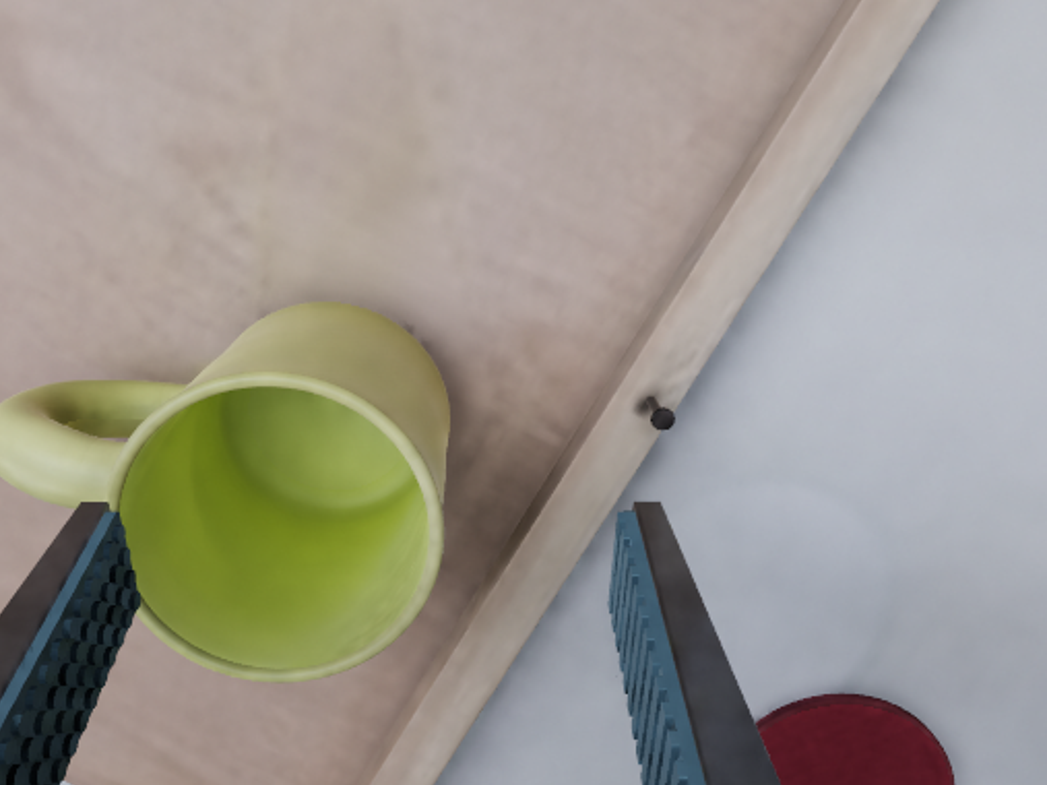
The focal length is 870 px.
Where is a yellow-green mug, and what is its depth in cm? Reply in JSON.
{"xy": [343, 480], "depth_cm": 29.6}
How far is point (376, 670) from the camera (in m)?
0.317
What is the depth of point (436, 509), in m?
0.201
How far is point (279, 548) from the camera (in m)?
0.266
